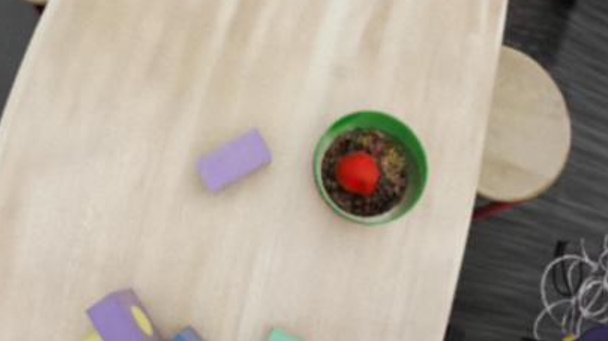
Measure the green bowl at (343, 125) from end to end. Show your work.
Actual size ~ 11.9 cm
Opposite edges: (371, 111), (371, 223)
Size in pixels = 223 - 111 = 112 px
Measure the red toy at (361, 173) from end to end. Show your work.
Actual size ~ 4.4 cm
Opposite edges: (335, 173), (377, 173)
Size in pixels = 377 - 335 = 42 px
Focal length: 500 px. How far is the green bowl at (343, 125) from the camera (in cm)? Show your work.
Depth = focal length * actual size / size in pixels = 500 * 11.9 / 112 = 53.1 cm
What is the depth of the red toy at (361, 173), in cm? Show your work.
Depth = focal length * actual size / size in pixels = 500 * 4.4 / 42 = 52.4 cm
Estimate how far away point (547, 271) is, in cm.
168.9
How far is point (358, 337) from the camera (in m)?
0.561
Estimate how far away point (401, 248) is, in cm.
57.4
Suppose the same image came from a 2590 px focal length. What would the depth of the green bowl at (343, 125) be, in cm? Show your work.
Depth = focal length * actual size / size in pixels = 2590 * 11.9 / 112 = 275.2 cm
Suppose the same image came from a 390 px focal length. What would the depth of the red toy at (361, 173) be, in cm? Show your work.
Depth = focal length * actual size / size in pixels = 390 * 4.4 / 42 = 40.9 cm
